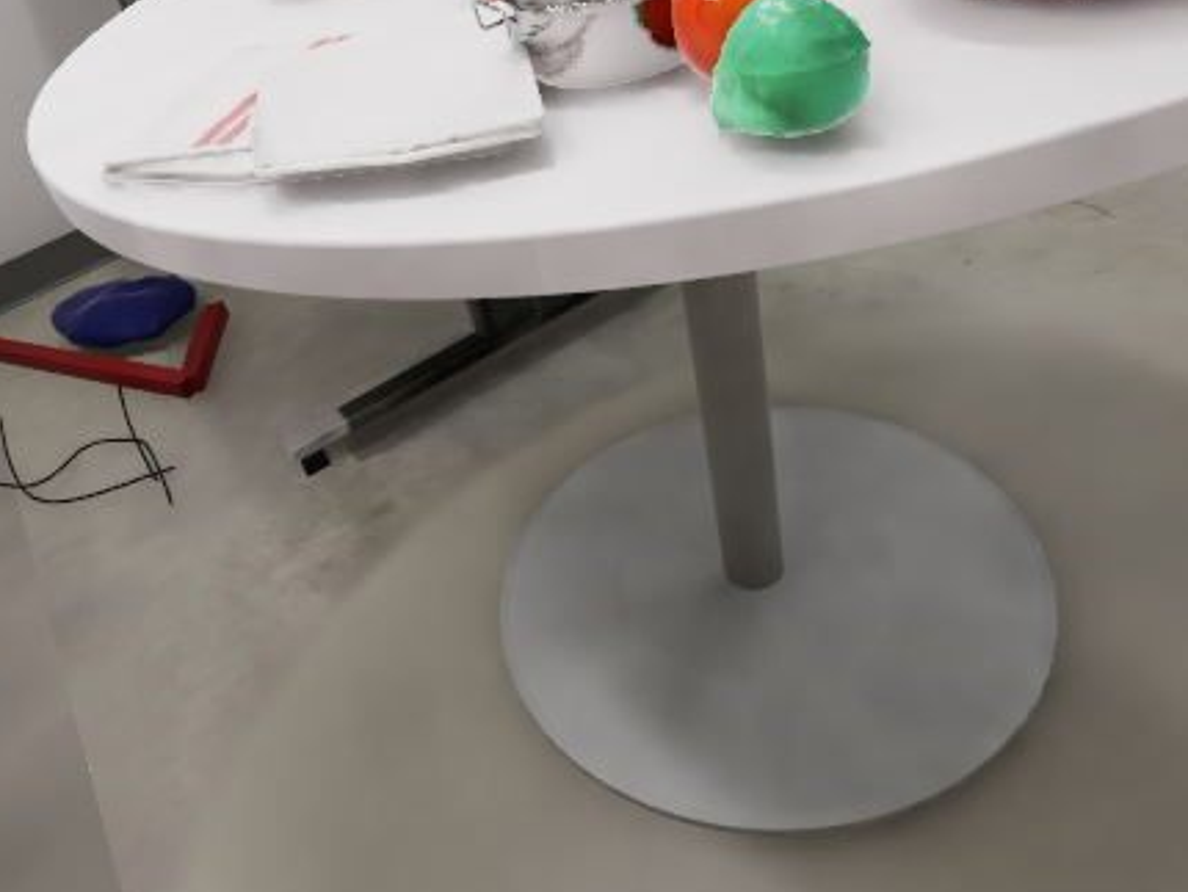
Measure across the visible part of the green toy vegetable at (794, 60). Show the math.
Physical span ≈ 4.8 cm
Edge pixels: (721, 54), (869, 67)
Span in pixels = √((869 − 721)² + (67 − 54)²) = 149 px
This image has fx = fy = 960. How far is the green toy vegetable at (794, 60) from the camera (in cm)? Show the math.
Depth = focal length × physical span / span in pixels = 960 × 4.8 / 149 = 30.9 cm
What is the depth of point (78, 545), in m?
1.478
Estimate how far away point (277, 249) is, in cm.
38.1
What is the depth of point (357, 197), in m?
0.392
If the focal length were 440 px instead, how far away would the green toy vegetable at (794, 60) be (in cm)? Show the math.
Depth = focal length × physical span / span in pixels = 440 × 4.8 / 149 = 14.2 cm
